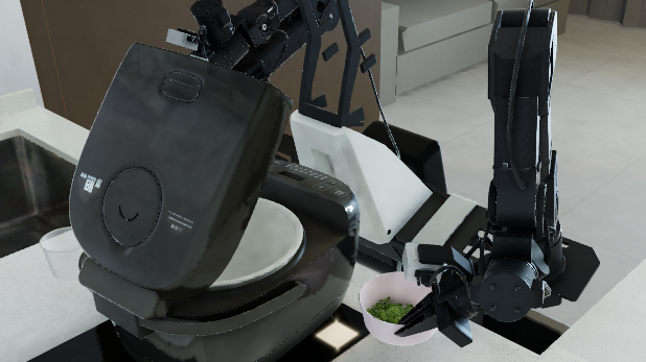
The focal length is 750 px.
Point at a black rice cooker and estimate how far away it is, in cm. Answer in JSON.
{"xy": [206, 139], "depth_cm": 82.4}
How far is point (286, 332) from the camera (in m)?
0.99
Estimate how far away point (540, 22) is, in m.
0.84
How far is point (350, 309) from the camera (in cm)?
114.5
